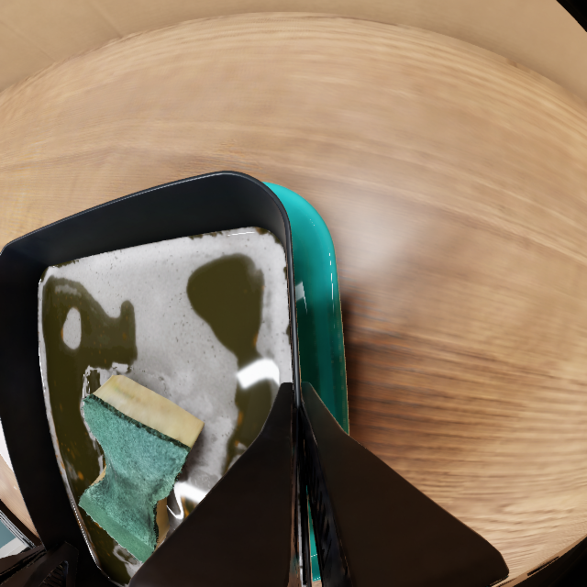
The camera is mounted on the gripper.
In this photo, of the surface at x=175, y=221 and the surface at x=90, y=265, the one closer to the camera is the surface at x=175, y=221.
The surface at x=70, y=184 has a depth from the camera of 20.3 centimetres.
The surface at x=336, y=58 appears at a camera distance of 17.2 centimetres.
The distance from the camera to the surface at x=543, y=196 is 15.1 centimetres.
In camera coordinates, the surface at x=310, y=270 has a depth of 16.7 centimetres.
